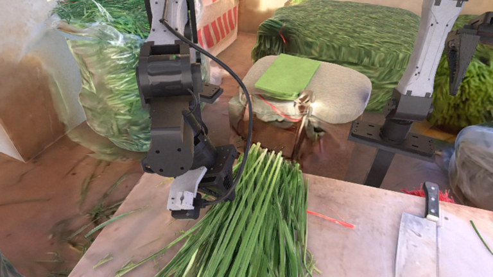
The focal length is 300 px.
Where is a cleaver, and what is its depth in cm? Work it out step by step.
Position in the image: (407, 254)
Endpoints: (399, 228), (435, 230)
Size in pixels = √((435 - 399)² + (230 - 228)²) = 36 px
Physical size ≈ 6.8 cm
Depth = focal length · physical size / size in pixels = 300 · 6.8 / 36 = 56.7 cm
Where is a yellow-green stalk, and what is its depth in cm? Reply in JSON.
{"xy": [190, 255], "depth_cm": 44.1}
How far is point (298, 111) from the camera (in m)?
0.96
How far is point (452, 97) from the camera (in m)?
1.26
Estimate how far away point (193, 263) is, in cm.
50.3
